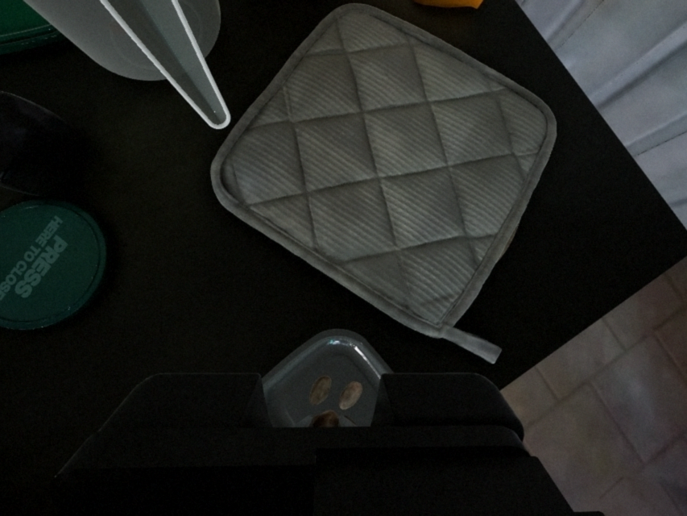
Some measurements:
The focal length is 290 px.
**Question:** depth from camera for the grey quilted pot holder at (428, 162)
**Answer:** 0.211 meters

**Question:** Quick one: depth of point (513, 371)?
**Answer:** 0.210 meters

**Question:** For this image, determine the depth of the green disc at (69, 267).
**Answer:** 0.195 meters

